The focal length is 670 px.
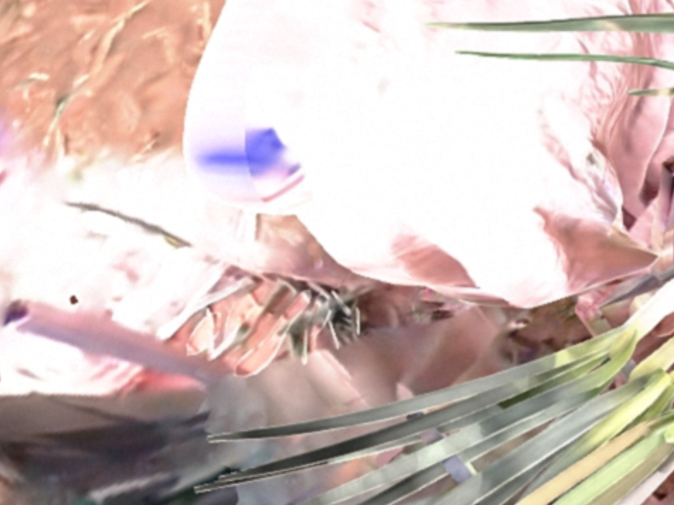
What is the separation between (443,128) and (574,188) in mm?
181

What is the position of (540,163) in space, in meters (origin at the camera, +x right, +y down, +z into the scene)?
(0.251, -0.104, 0.838)

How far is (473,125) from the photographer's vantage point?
876 millimetres

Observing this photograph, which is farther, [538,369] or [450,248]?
[450,248]

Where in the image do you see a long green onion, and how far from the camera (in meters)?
(643, 384), 0.780 meters

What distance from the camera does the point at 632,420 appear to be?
2.533ft

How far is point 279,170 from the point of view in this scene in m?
0.898

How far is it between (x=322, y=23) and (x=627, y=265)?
503mm

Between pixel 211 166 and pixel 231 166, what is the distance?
0.051m

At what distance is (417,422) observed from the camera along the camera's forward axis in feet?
2.590

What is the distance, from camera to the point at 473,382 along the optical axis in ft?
2.597

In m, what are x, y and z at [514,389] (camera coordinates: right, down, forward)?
(0.218, 0.168, 0.792)

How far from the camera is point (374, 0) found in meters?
0.940

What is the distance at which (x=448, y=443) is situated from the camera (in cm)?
77.3

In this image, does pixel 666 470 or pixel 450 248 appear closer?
pixel 666 470

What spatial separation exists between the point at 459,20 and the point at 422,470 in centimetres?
55.9

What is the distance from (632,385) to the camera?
2.539 ft
